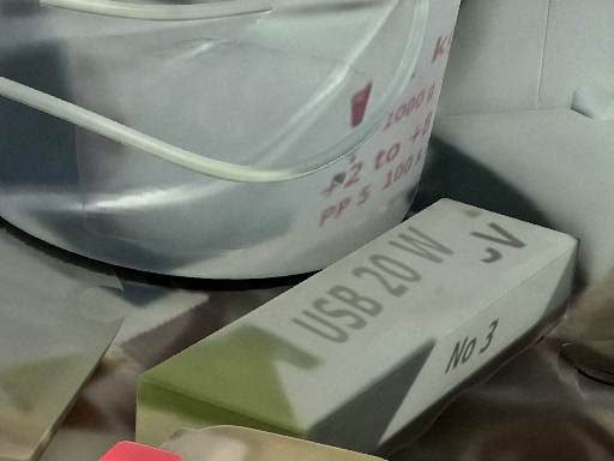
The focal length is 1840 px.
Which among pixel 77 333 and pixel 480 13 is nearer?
pixel 77 333

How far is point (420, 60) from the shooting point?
1.569ft

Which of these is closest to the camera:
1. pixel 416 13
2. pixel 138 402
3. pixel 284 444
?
pixel 284 444

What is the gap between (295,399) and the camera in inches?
15.62

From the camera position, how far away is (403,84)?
0.424m

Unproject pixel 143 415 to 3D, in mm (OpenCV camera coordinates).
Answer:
(-36, 40, 403)

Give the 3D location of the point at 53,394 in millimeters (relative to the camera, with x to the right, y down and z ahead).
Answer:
(-61, 39, 444)

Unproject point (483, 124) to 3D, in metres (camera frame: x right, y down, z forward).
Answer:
(0.052, -0.031, 0.541)

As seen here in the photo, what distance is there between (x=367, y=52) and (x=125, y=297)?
89 mm

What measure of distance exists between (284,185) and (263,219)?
0.035ft

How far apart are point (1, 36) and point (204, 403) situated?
126 millimetres

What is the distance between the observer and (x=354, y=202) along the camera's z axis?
48.5 centimetres

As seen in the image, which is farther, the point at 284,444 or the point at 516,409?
the point at 516,409

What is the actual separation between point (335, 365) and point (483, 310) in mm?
49

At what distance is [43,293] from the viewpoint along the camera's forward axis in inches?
18.73

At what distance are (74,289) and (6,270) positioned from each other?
2.0 centimetres

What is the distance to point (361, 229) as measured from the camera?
493 millimetres

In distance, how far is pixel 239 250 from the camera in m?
0.475

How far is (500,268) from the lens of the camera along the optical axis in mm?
461

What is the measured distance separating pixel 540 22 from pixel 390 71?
0.269 feet

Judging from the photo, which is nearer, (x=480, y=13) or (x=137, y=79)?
(x=137, y=79)

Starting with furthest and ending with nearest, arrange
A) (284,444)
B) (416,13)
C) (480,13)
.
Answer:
(480,13)
(416,13)
(284,444)

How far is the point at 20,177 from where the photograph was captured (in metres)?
0.479
